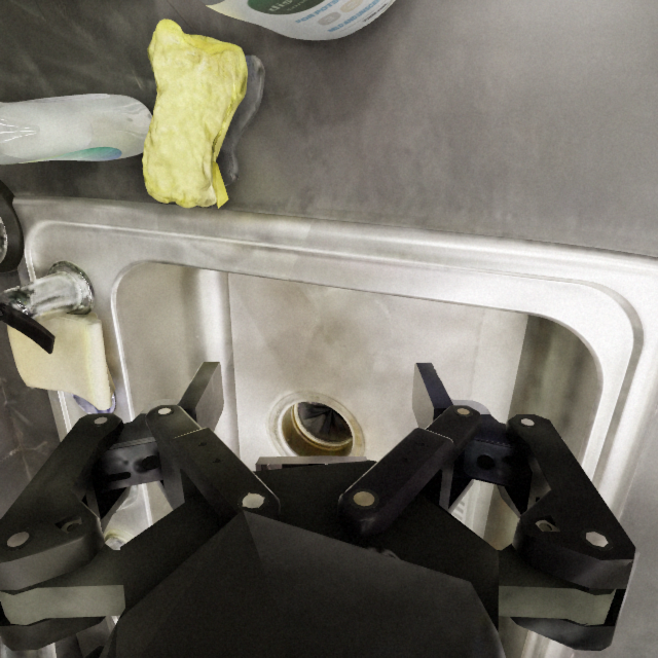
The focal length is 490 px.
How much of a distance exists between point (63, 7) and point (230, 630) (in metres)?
0.396

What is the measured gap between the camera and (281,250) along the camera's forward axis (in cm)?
33.6

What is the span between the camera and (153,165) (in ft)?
1.045

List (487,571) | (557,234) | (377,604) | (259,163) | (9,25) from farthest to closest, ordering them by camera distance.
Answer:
(9,25), (259,163), (557,234), (487,571), (377,604)

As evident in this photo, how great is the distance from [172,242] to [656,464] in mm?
358

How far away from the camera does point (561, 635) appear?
0.111 m

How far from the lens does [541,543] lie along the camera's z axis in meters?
0.106

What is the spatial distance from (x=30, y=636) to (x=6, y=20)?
0.398 metres

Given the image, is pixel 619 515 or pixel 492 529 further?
pixel 492 529

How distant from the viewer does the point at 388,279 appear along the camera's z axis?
0.318 meters

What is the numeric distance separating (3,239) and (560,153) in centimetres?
41.3

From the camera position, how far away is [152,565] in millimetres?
104

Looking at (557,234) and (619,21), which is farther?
(557,234)

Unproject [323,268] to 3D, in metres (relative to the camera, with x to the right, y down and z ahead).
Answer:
(-0.004, -0.040, 0.331)

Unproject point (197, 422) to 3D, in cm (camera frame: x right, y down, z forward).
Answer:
(-4.4, 3.1, 16.6)

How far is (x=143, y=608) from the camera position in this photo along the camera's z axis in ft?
0.271

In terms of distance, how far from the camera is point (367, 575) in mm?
76
